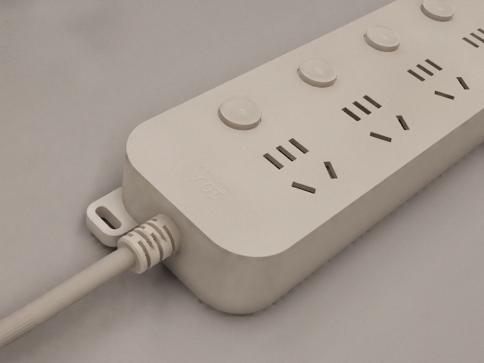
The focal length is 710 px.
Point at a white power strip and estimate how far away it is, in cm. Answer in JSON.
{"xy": [273, 191], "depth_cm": 22.4}
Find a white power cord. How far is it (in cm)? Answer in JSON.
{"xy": [8, 325], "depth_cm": 19.0}
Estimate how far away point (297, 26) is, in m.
0.347
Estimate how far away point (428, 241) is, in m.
0.262
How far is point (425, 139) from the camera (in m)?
0.255
